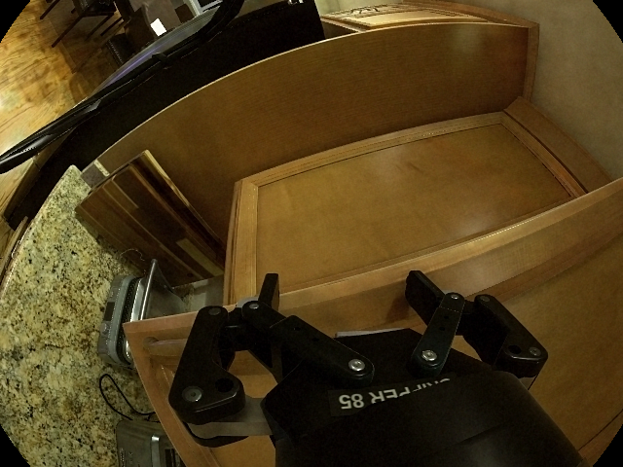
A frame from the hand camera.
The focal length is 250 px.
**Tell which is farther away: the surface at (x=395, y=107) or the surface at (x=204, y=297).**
Depth comparison of the surface at (x=395, y=107) and the surface at (x=204, y=297): the farther is the surface at (x=204, y=297).

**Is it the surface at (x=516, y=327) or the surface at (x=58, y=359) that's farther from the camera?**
Of the surface at (x=516, y=327) and the surface at (x=58, y=359), the one with the larger depth is the surface at (x=58, y=359).

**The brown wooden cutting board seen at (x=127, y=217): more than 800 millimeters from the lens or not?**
No.

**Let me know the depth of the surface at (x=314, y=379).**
The surface at (x=314, y=379) appears at a camera distance of 71 millimeters.

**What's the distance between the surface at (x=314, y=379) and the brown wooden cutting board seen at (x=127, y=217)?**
The estimated distance from the brown wooden cutting board seen at (x=127, y=217) to the surface at (x=314, y=379) is 740 millimeters.

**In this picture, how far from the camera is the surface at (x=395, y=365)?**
Relative to the camera, the surface at (x=395, y=365) sits at a depth of 75 millimeters.

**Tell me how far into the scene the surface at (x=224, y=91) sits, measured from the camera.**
The surface at (x=224, y=91) is at a depth of 522 millimeters.

